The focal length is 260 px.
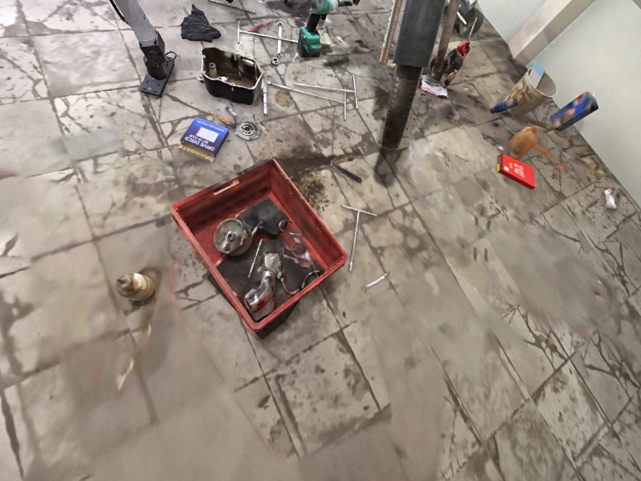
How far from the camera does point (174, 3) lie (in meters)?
1.185

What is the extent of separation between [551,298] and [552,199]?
579mm

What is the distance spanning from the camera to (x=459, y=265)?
1.142 m

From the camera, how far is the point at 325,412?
83.3 centimetres

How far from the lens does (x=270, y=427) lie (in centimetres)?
78.3

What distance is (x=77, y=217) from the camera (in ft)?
2.704

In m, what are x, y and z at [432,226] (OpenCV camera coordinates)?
(0.499, -0.061, 1.170)

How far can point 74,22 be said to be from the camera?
103.1 cm

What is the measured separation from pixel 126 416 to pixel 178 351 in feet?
0.622

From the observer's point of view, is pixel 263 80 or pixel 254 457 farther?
pixel 263 80

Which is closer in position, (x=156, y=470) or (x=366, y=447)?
(x=156, y=470)

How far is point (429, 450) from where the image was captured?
0.878 metres

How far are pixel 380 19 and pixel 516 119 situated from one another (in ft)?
3.292

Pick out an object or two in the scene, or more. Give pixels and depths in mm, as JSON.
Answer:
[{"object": "dark grey cloth", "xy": [192, 29], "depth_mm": 1154}, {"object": "bucket", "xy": [528, 93], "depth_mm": 1450}, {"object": "wheel hub", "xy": [237, 240], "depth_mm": 837}, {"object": "open engine side cover", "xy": [231, 73], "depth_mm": 1134}]

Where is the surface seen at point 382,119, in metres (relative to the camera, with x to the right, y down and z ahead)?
(0.306, -0.594, 1.295)

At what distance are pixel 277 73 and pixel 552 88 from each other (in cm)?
154.2

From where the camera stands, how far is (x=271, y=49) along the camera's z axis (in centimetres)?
125.1

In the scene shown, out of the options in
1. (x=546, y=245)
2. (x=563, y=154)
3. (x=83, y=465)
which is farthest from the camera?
(x=563, y=154)
